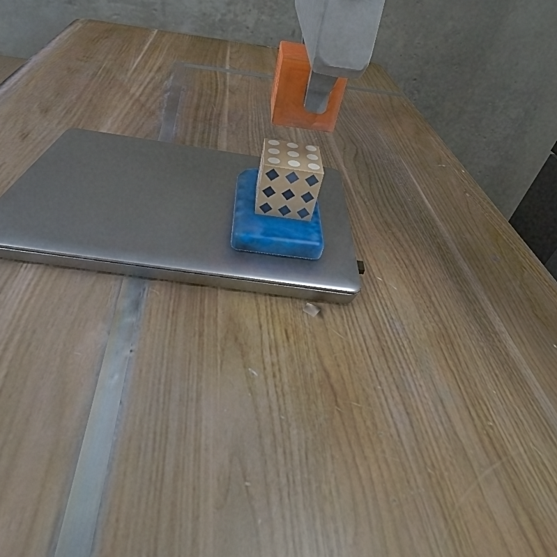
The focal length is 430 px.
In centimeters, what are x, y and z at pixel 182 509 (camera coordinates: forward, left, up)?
(26.8, 5.8, -13.8)

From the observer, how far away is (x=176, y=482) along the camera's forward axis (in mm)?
278

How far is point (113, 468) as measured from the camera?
27.8 centimetres

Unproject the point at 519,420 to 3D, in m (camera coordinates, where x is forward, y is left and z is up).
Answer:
(0.355, -0.194, -0.114)

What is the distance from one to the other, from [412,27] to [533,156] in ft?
1.94

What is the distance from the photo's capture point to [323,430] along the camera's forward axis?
1.050ft

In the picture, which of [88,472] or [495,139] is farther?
[495,139]

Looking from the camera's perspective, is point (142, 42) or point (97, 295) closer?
point (97, 295)

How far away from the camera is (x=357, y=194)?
57.4 cm

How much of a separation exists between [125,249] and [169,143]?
0.22 meters

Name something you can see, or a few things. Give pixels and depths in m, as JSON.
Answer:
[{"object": "silver laptop", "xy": [182, 208], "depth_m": 0.447}, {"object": "patterned cube", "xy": [302, 173], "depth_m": 0.391}, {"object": "flat blue container", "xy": [304, 238], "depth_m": 0.407}]

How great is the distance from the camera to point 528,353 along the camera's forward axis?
0.41 metres

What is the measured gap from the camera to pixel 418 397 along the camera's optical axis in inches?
13.97

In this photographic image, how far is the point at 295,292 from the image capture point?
402 mm

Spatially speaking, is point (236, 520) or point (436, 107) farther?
point (436, 107)

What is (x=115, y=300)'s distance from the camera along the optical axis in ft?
1.23

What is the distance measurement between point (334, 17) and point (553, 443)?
0.35 m

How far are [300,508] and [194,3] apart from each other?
1.06 m
